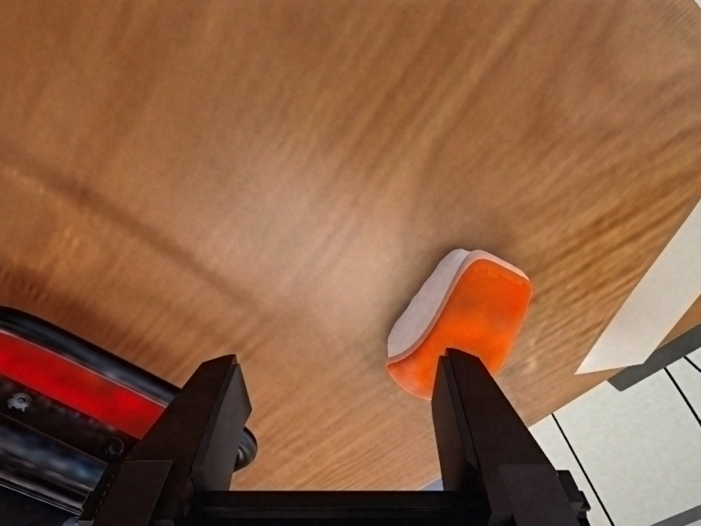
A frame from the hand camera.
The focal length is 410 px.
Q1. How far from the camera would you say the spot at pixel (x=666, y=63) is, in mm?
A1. about 119 millimetres

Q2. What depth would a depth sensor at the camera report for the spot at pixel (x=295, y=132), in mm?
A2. about 128 millimetres

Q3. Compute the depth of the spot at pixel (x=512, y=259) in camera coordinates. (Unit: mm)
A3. about 153 millimetres

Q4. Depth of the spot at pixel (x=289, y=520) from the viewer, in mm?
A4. about 82 millimetres

